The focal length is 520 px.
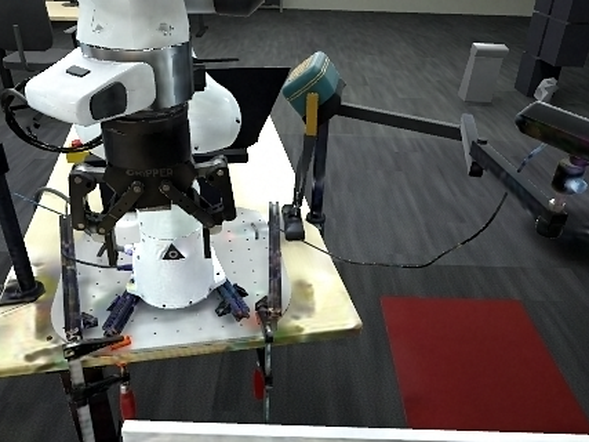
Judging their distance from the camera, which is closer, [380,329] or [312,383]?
[312,383]

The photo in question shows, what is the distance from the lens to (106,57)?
380 mm

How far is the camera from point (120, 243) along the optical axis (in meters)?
1.16

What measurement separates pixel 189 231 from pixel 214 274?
0.413 ft

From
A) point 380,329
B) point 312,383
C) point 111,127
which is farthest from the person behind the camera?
point 380,329

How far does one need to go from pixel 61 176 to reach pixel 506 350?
1744 millimetres

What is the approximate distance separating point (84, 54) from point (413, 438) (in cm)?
65.9

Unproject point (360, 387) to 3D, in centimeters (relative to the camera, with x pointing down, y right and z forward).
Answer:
(60.7, 24.1, 188.6)

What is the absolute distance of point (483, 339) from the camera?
2112mm

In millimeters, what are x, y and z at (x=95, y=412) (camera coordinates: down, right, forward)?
(383, -399, 1034)

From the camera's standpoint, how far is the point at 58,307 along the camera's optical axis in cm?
97.0

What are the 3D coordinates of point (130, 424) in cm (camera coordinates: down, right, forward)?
(29.8, -24.1, 75.6)

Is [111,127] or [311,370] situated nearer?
[111,127]

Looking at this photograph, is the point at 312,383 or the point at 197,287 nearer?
the point at 197,287

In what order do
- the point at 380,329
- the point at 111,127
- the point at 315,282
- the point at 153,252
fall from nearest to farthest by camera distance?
1. the point at 111,127
2. the point at 153,252
3. the point at 315,282
4. the point at 380,329

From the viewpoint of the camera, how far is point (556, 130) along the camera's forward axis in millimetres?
573

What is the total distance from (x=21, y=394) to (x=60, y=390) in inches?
5.07

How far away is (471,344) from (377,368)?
416mm

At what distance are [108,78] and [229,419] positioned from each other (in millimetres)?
1586

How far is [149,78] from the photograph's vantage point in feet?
1.27

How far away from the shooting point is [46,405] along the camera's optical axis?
1776 mm

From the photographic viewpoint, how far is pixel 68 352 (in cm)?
84.3

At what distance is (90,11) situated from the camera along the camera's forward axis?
0.37m
